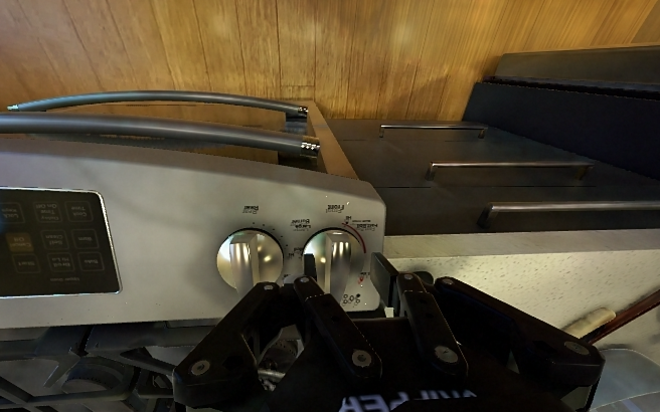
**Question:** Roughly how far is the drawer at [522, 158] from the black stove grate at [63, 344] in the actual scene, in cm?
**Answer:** approx 87.2 cm

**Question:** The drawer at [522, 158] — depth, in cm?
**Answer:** About 62.2 cm.

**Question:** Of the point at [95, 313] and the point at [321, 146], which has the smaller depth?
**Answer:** Pretty sure it's the point at [95, 313].

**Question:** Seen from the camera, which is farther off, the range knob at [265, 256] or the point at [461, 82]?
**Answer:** The farther one is the point at [461, 82].

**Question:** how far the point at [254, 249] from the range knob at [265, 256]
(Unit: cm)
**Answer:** They're about 1.4 cm apart.

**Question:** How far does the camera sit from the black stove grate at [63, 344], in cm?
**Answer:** It's roughly 17.8 cm from the lens.

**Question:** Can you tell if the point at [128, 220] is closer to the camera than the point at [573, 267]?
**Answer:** yes

